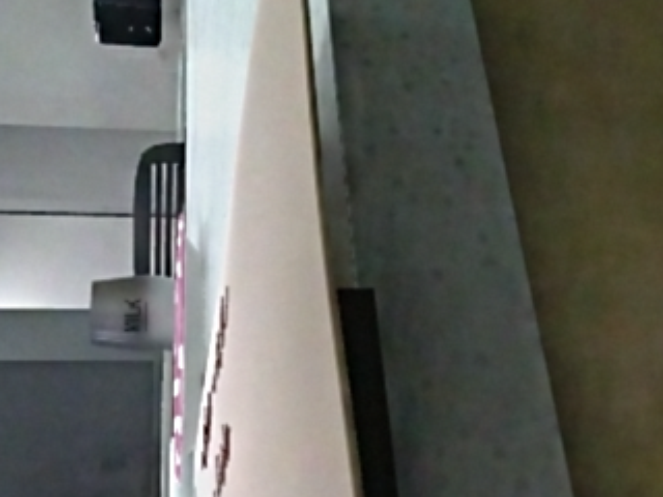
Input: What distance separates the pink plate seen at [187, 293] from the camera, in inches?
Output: 29.0
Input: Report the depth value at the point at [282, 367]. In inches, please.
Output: 6.1
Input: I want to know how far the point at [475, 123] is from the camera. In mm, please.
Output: 198
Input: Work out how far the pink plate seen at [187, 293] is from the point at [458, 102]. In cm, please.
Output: 55.7
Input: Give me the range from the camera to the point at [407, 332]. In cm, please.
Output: 16.9
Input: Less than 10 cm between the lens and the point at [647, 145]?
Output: no
